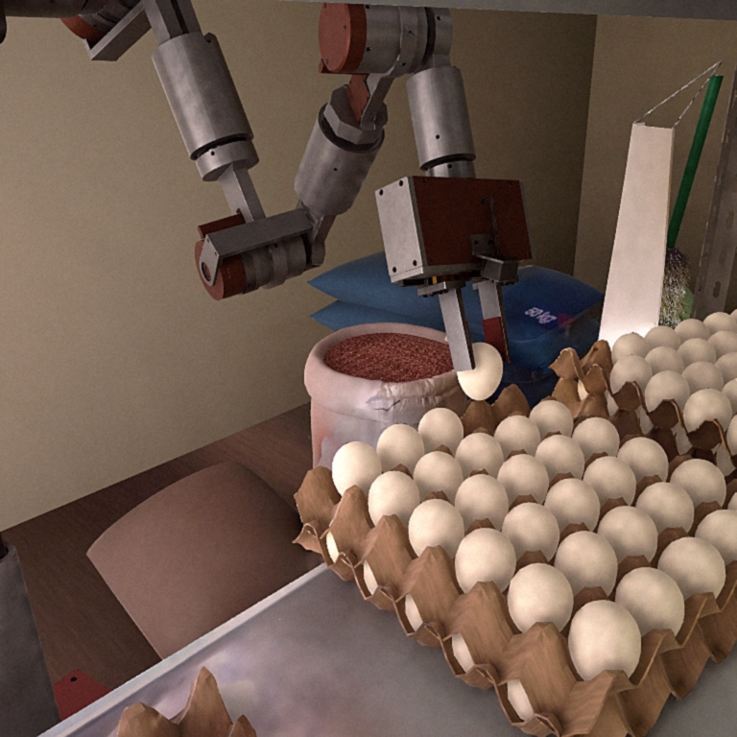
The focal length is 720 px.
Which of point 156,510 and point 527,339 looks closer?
point 156,510

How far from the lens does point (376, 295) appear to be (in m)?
2.265

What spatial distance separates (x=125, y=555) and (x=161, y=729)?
4.706ft

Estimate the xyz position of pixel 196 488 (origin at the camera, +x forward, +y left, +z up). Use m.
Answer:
(1.888, 0.450, -0.315)

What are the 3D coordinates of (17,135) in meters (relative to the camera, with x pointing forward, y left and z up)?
(2.091, 1.016, 0.674)

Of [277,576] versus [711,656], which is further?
[277,576]

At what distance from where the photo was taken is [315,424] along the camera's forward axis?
5.872 feet

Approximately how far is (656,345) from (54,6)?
781 millimetres

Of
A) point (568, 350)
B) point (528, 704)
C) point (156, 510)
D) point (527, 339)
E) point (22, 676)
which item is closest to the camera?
point (528, 704)

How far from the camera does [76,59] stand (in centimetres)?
214.7

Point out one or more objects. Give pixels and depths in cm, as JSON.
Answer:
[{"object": "white panel", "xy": [632, 305], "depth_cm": 102.9}, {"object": "egg", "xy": [479, 386], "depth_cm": 65.5}]

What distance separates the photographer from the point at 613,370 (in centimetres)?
77.1

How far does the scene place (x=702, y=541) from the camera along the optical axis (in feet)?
1.588

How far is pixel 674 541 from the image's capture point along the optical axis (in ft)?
1.626

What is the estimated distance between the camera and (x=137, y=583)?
169.8cm

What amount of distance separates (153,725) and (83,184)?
2.136 m

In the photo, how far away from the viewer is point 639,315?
40.22 inches

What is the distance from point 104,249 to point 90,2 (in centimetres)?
162.1
